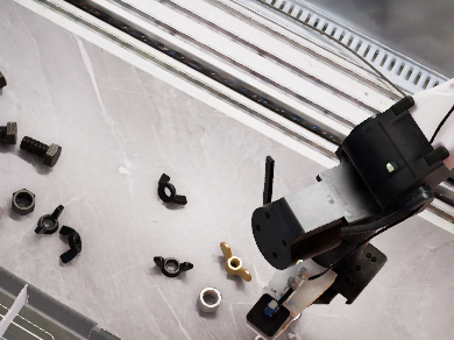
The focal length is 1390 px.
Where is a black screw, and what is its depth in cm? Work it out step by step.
Location: (50, 161)
Edge pixels: (21, 142), (59, 158)
Apparent size = √((59 − 21)² + (158 − 142)²) = 41 px
Physical size ≈ 4.3 cm
Depth = focal length × physical size ÷ apparent size = 1390 × 4.3 ÷ 41 = 145.8 cm
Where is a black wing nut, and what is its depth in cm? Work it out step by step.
Location: (69, 254)
Edge pixels: (70, 227), (70, 260)
Apparent size = 260 − 227 = 33 px
Physical size ≈ 3.6 cm
Depth = focal length × physical size ÷ apparent size = 1390 × 3.6 ÷ 33 = 151.6 cm
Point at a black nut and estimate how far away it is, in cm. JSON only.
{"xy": [22, 211], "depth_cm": 142.4}
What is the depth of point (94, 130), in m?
1.489
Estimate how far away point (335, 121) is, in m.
1.546
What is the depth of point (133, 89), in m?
1.517
